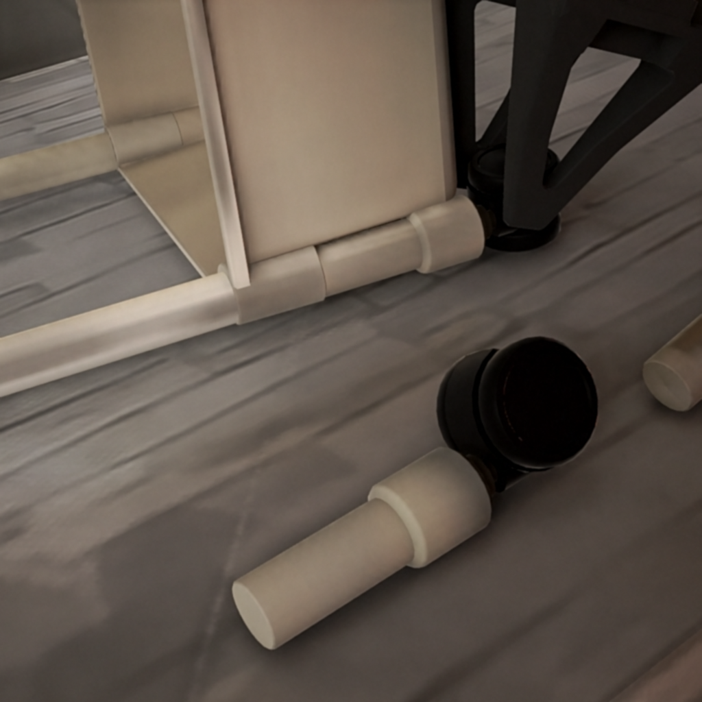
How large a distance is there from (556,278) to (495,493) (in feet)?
0.35

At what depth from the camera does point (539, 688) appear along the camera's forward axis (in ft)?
0.72

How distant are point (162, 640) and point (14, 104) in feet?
1.38

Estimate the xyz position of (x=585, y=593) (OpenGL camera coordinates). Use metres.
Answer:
(0.049, -0.050, -0.238)

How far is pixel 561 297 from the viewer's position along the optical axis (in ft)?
1.14

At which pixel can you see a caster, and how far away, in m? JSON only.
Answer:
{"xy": [505, 415], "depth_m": 0.248}

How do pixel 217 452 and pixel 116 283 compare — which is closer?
pixel 217 452

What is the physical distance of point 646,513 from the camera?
0.844ft

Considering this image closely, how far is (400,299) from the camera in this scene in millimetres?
359

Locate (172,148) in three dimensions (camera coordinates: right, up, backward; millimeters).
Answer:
(-72, 81, -461)

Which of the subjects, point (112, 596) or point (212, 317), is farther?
point (212, 317)

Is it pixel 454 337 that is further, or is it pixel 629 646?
pixel 454 337

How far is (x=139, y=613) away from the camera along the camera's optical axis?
25.0 centimetres

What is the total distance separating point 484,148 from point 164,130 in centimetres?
14.6

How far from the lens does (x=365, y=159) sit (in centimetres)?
33.2

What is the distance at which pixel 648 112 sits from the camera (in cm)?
33.8

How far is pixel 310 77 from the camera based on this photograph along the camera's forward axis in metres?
0.31

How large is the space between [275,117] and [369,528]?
129 mm
